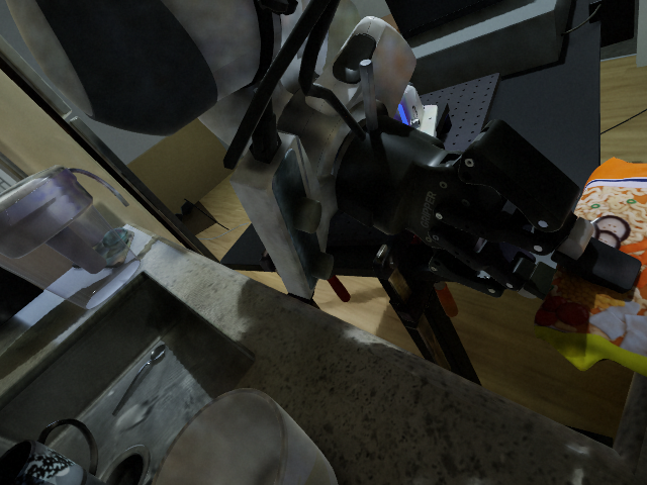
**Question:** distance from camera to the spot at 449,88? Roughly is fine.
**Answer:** Maybe 72 cm.

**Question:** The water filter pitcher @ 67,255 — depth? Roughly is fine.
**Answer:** Somewhere near 73 cm.

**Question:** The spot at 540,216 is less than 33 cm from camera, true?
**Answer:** Yes

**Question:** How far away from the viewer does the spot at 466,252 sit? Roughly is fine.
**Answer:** Roughly 22 cm.

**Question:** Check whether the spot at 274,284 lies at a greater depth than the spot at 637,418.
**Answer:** Yes

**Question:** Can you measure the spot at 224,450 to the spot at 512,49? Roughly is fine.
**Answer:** About 77 cm.

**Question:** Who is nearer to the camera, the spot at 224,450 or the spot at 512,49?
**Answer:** the spot at 224,450

